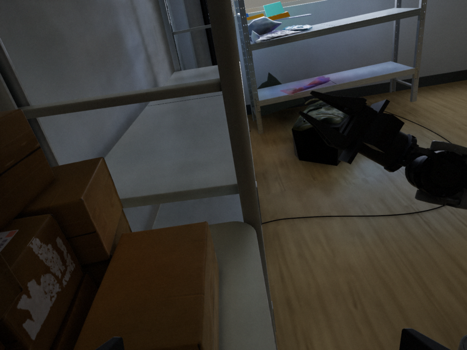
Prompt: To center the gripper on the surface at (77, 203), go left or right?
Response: Left

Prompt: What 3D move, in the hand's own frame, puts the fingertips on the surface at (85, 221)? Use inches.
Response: Left 7.9 in, down 3.0 in and forward 10.5 in

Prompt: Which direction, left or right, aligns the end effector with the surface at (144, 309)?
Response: Left

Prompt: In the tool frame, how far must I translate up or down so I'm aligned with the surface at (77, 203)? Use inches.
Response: Down 2.0 in

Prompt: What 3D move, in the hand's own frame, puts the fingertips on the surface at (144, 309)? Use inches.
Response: Left 4.4 in, down 5.8 in and forward 7.8 in

